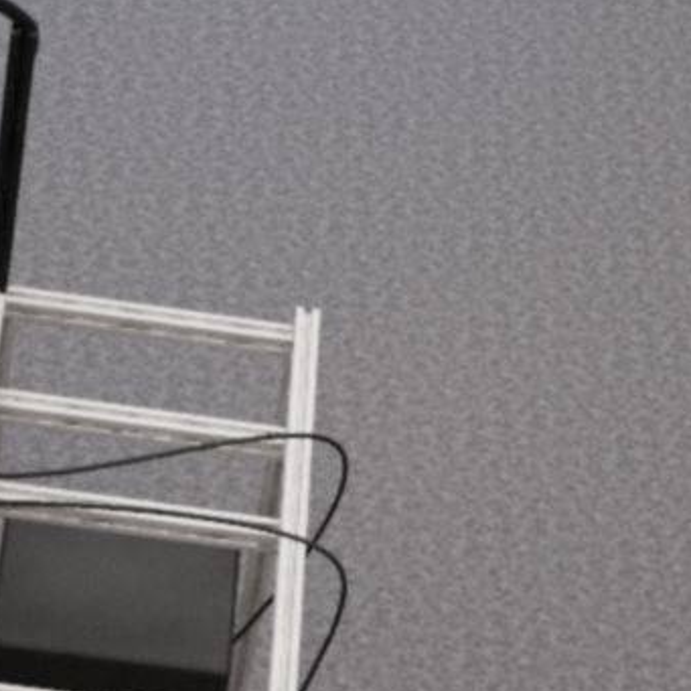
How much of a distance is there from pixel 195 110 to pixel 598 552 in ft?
2.57

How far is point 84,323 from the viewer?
2.87m

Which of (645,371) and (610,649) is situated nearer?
(610,649)

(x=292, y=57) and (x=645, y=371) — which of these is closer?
(x=645, y=371)

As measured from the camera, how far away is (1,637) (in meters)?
2.89

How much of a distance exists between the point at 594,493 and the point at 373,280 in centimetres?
37.9

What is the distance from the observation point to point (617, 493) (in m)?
3.65

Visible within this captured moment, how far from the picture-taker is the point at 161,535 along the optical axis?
2.70m

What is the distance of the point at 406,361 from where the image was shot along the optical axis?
3757 millimetres

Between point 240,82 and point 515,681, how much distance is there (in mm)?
955

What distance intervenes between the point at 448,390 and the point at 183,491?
0.34 metres

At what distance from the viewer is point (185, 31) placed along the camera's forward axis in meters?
4.14

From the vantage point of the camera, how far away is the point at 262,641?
11.209ft

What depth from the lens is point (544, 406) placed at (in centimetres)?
373.8

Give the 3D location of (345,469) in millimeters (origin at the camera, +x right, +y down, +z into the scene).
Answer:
(0, 97, 2735)

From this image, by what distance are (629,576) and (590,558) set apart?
0.04 metres

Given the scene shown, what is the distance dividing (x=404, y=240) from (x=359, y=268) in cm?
7.7

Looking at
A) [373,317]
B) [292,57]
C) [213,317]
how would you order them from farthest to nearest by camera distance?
[292,57] > [373,317] > [213,317]

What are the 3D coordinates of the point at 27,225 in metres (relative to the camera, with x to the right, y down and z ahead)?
(-0.348, -0.131, 3.828)

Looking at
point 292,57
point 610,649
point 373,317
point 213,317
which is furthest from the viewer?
point 292,57

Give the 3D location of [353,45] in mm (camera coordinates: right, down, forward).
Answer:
(10, -356, 4166)

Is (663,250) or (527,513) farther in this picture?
(663,250)

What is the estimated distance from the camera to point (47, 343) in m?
3.69
